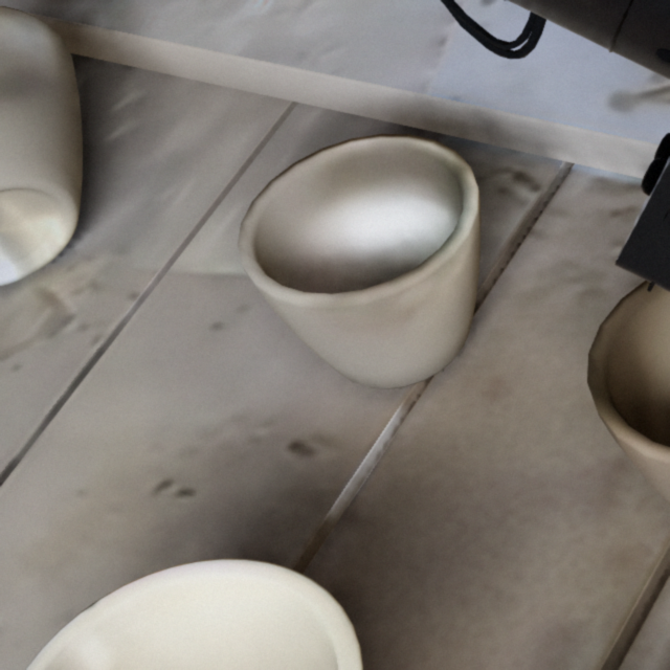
**Is the clay cup near (361, 254) nearer the camera than the point at (110, 625), or is it the reverse?**
The point at (110, 625)

**At what distance from the camera does the point at (649, 123) appear, in millimeters?**
Around 549 millimetres

**Hey, which is nearer the camera, the point at (154, 630) or the point at (330, 86)?**
The point at (154, 630)

